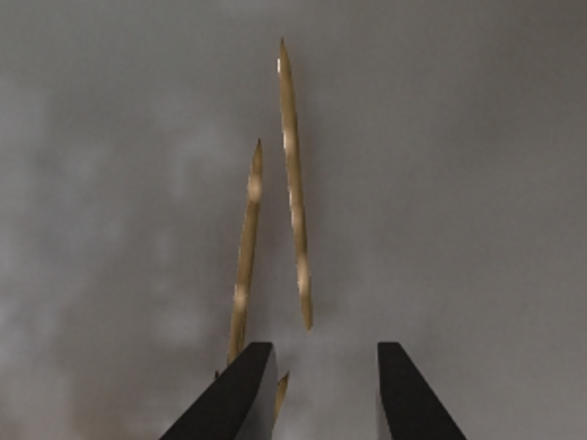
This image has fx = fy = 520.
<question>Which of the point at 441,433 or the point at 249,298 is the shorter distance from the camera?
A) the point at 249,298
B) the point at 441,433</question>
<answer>B</answer>
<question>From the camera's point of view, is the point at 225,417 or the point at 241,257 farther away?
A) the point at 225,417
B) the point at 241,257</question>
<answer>B</answer>
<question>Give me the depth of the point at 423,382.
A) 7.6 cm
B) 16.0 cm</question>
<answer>A</answer>
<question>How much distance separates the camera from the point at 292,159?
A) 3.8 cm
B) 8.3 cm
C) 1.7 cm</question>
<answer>B</answer>
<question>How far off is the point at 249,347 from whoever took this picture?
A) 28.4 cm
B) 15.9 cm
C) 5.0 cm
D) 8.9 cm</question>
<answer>D</answer>
